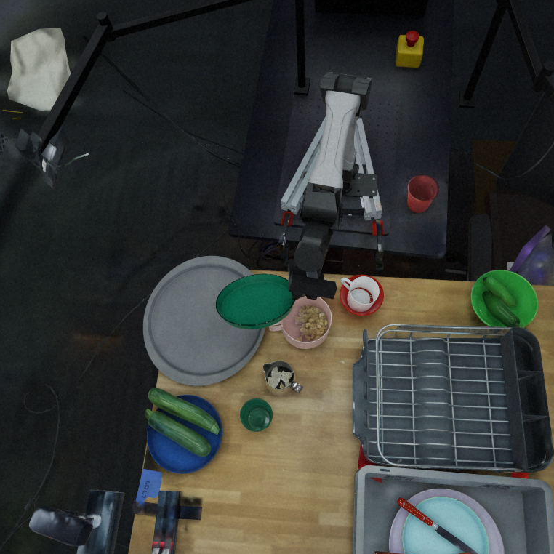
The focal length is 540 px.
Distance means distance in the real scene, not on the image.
Question: Between pixel (413, 491) and pixel (504, 462), what's the distance?
Answer: About 0.21 metres.

Question: If I'm looking through this camera, how far away is the green plate seen at (233, 302)?
Answer: About 1.26 metres.

Question: What's the camera's distance to pixel (325, 134)?
Answer: About 1.04 metres.

Question: How far is the dark grey holder seen at (523, 349) located from pixel (325, 134)?
Answer: About 0.69 metres.

Question: Distance of the dark grey holder seen at (523, 349) from the lens?
Answer: About 1.27 metres.

